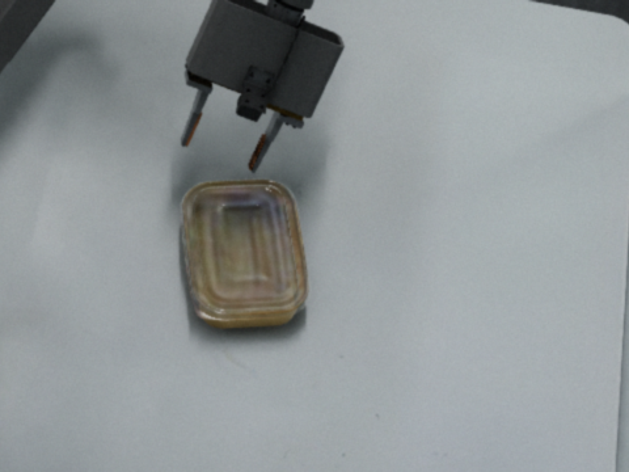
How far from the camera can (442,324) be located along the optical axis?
2362 millimetres

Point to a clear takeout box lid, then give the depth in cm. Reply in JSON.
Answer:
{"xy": [239, 268], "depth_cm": 231.7}

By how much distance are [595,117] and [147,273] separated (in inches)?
21.65

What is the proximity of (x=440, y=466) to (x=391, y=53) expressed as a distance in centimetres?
52.3

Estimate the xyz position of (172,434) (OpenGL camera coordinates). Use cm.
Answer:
(-14.1, -19.7, -225.1)

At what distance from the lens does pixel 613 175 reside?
98.36 inches

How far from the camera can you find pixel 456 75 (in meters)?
2.55

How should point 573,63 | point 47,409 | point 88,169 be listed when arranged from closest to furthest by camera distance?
point 47,409
point 88,169
point 573,63

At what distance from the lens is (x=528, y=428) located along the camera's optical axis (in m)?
2.31

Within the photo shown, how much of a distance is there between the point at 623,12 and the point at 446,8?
1.15m

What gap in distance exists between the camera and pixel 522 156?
8.191ft

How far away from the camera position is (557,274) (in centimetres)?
241.5

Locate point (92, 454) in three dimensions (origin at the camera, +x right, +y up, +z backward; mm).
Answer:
(-217, -214, -2228)

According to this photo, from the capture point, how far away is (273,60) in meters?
2.28

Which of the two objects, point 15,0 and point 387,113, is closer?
point 15,0

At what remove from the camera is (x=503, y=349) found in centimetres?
235.4

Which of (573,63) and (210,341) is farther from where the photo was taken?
(573,63)

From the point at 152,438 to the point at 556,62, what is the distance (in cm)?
67.6
